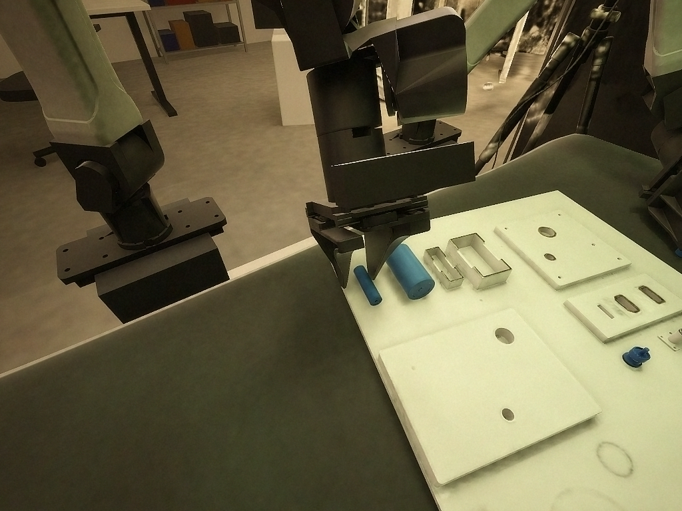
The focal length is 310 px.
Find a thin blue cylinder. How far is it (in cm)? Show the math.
Pixel: (361, 277)
Edges: (357, 266), (377, 304)
Apparent size = √((377 - 357)² + (304 - 266)²) = 43 px
Physical size ≈ 5.0 cm
Distance from the camera = focal length · physical size / apparent size = 310 · 5.0 / 43 = 36.0 cm
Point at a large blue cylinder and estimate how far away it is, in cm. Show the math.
Pixel: (401, 257)
Edges: (397, 281), (421, 263)
Apparent size = √((421 - 397)² + (281 - 263)²) = 30 px
Physical size ≈ 3.2 cm
Distance from the camera = focal length · physical size / apparent size = 310 · 3.2 / 30 = 33.1 cm
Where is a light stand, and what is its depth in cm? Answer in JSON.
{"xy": [603, 18], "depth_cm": 58.5}
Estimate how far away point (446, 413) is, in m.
0.247
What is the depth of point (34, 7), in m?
0.225
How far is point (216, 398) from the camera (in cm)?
27.4
